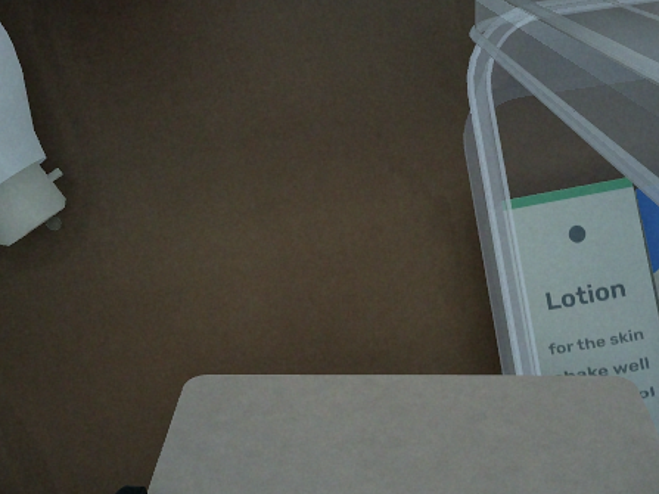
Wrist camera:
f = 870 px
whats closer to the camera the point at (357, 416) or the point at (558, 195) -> point at (357, 416)
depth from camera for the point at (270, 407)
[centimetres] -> 13.4
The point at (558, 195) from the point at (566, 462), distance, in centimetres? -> 8.1
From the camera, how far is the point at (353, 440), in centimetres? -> 12.6
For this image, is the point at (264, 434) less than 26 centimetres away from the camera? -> yes
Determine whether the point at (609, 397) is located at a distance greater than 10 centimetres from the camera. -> yes
